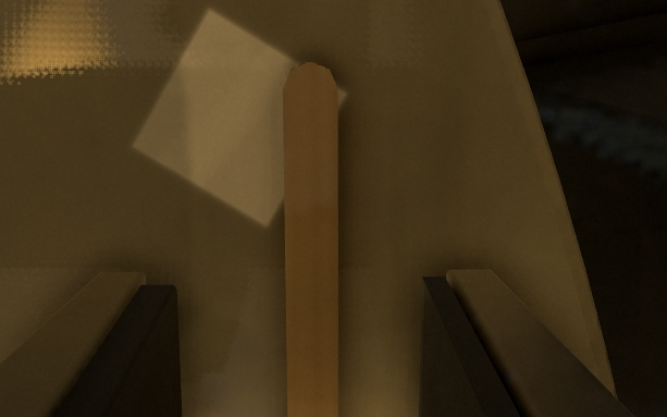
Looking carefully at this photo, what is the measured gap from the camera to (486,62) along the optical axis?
3.30 inches

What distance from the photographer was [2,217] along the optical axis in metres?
0.086

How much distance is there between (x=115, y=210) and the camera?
86 mm

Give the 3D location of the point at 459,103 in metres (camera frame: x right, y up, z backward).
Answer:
(0.013, 0.011, -0.085)

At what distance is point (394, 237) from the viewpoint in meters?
0.088

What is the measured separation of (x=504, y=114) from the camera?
85 millimetres

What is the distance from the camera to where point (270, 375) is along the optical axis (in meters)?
0.091

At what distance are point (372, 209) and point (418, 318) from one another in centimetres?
1.3

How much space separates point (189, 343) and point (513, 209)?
0.038m

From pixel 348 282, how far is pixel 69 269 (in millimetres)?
30

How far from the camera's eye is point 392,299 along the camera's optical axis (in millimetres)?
89

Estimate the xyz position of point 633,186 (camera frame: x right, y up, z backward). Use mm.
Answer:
(101, 7, -274)

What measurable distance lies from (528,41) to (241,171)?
0.499 meters

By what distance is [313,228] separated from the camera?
0.085m

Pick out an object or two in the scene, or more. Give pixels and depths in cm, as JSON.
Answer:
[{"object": "wooden stick", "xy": [315, 298], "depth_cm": 8.7}]
